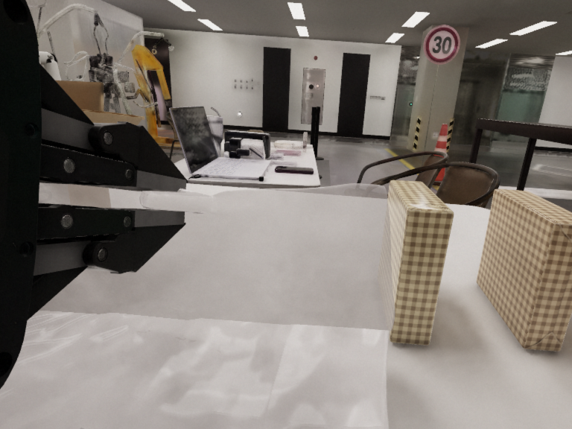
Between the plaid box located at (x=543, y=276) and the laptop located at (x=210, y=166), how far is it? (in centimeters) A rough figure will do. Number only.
125
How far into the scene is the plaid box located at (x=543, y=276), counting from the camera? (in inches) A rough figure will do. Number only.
9
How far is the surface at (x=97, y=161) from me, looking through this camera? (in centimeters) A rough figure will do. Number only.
11
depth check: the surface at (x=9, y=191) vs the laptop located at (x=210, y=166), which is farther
laptop located at (x=210, y=166)
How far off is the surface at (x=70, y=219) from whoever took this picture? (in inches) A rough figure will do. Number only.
4
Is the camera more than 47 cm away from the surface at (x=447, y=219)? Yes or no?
no
